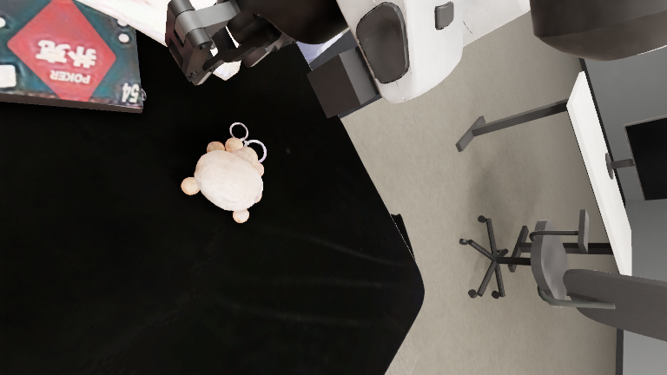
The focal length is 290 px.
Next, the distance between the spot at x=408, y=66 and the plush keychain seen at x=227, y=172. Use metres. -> About 0.201m.
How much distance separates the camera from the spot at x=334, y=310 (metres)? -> About 0.387m.
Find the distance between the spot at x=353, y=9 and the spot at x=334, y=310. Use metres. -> About 0.358m.
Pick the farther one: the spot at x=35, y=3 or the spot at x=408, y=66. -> The spot at x=35, y=3.
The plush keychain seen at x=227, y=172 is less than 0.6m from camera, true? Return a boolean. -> True
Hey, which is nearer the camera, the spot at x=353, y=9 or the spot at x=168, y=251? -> The spot at x=353, y=9.
